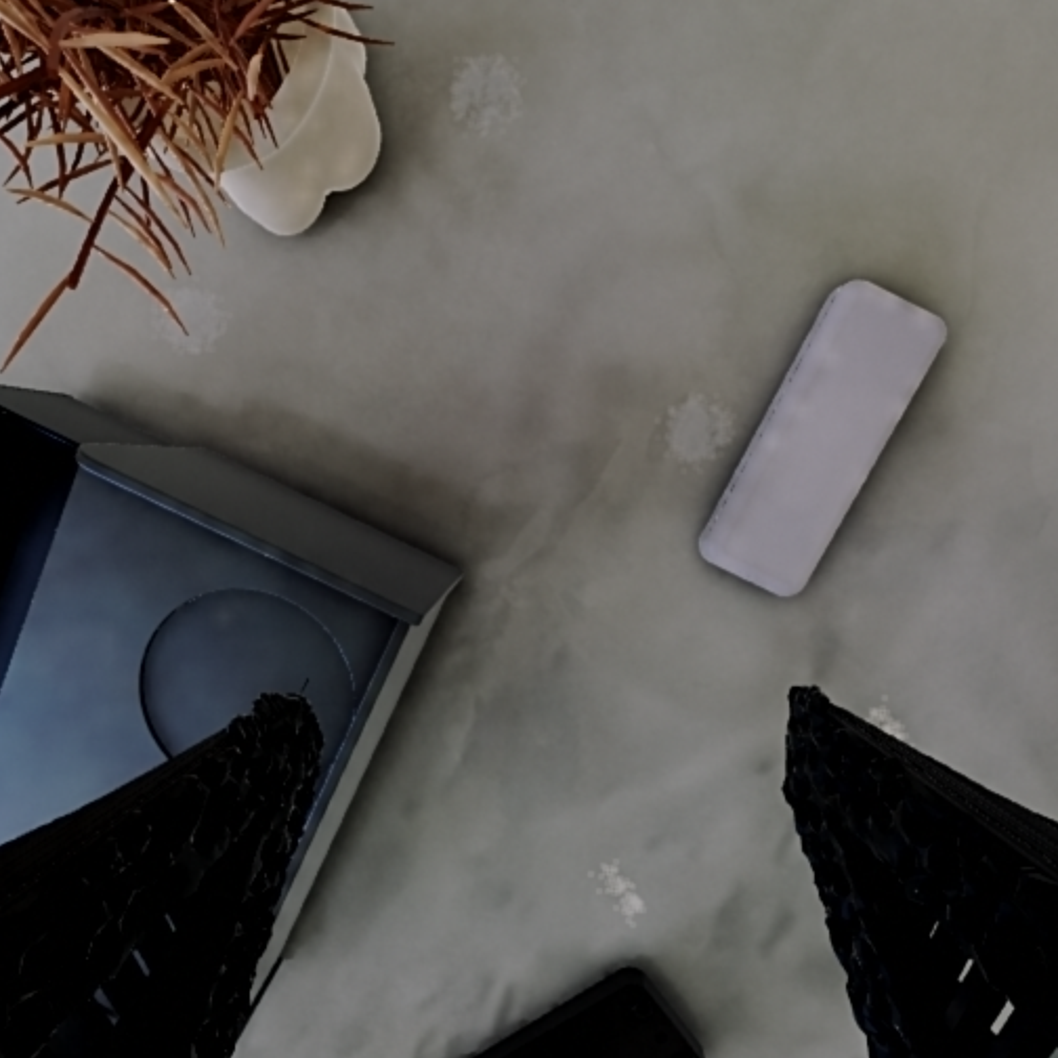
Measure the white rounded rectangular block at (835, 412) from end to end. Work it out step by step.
Physical size: about 13.2 cm
Opposite edges: (747, 579), (898, 296)
Size in the image = sqrt((898 - 747)^2 + (579 - 296)^2) = 321 px
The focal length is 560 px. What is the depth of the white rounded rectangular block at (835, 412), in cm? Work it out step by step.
Depth = focal length * physical size / size in the image = 560 * 13.2 / 321 = 23.0 cm
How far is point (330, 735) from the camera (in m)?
0.214
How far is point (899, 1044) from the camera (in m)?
0.067
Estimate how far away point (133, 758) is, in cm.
21.7
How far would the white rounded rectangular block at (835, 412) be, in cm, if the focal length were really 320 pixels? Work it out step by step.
Depth = focal length * physical size / size in the image = 320 * 13.2 / 321 = 13.2 cm
